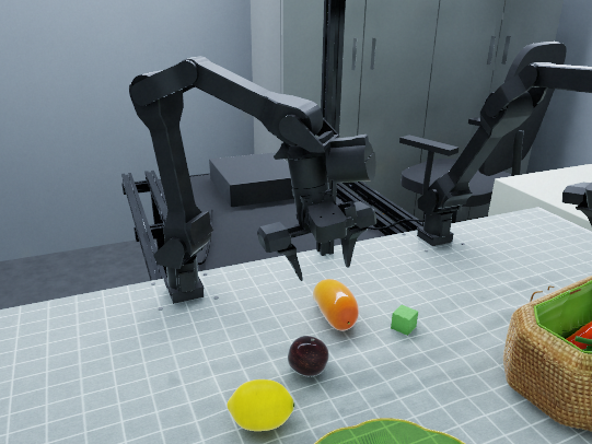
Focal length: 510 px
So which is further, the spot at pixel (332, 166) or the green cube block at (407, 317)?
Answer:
green cube block at (407, 317)
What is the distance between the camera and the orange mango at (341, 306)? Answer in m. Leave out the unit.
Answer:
0.856
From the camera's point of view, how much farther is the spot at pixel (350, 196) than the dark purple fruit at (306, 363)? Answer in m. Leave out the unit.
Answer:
0.751
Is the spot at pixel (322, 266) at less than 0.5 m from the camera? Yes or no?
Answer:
no
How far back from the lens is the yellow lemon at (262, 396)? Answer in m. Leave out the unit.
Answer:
0.650
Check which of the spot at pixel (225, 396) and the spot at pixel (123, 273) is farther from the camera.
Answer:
spot at pixel (123, 273)
